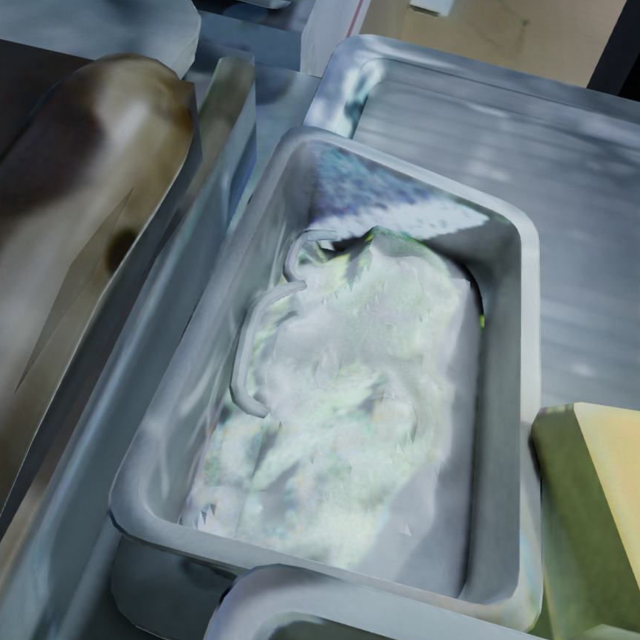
Depth reading at the surface at <362, 398>? [centimeters]
=> 31.7
Where along the depth axis is the surface at <586, 525>, counting from the camera? [centimeters]
=> 24.3
How far away does the surface at <472, 210> sit from the point where this was shot? [centimeters]
=> 35.8
So how far away from us is the surface at <359, 486> in this picture? [centimeters]
=> 30.3
Which is nearer to the camera, would you say: the surface at <131, 581> or the surface at <463, 211>?
=> surface at <131, 581>
